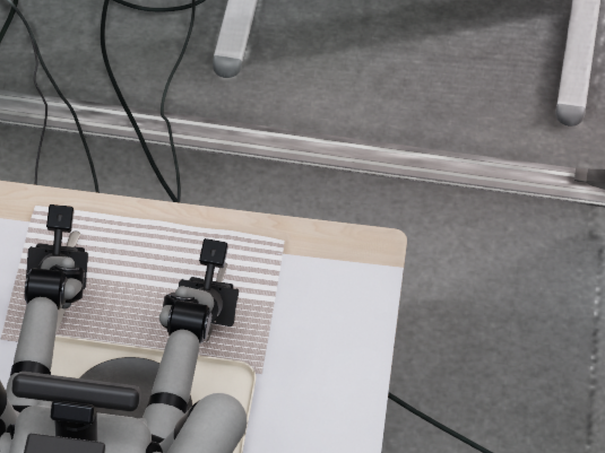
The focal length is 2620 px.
In camera coordinates, the point at (146,294) has a depth of 14.8 ft.
In camera coordinates, the point at (176,186) has a depth of 17.9 ft.
In camera coordinates, the point at (276,235) has a depth of 15.2 ft.
In camera coordinates, the point at (527,189) has a depth of 17.9 ft.
